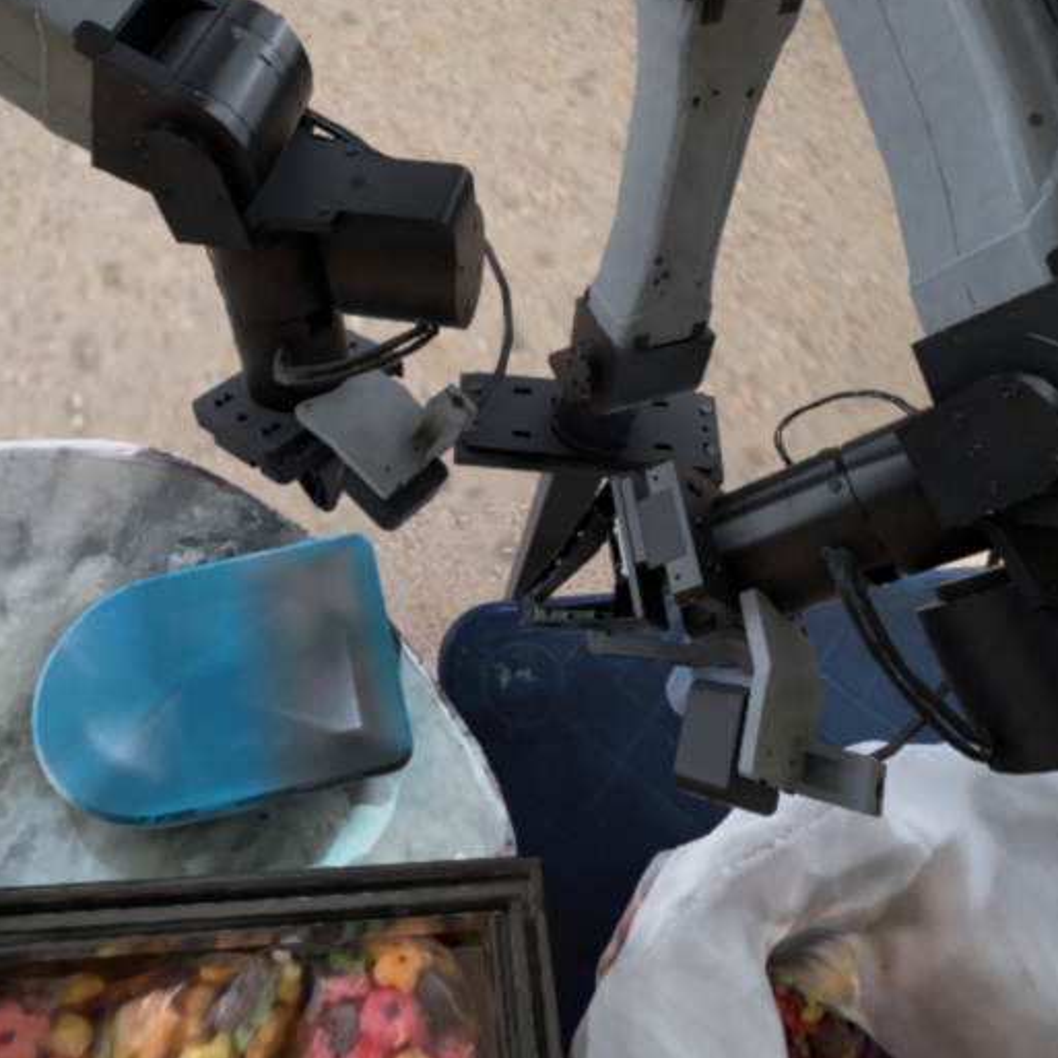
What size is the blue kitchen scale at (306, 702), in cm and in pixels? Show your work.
Physical size: about 20.5 cm
Opposite edges: (33, 730), (393, 650)
Apparent size = sqrt((393 - 33)^2 + (730 - 650)^2) = 369 px
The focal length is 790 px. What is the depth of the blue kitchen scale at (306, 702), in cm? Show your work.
Distance = focal length * physical size / apparent size = 790 * 20.5 / 369 = 43.9 cm
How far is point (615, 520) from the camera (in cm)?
33.4
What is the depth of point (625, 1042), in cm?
34.7
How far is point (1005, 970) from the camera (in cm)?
44.1
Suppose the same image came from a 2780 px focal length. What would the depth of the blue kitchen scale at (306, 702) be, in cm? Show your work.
Distance = focal length * physical size / apparent size = 2780 * 20.5 / 369 = 154.4 cm
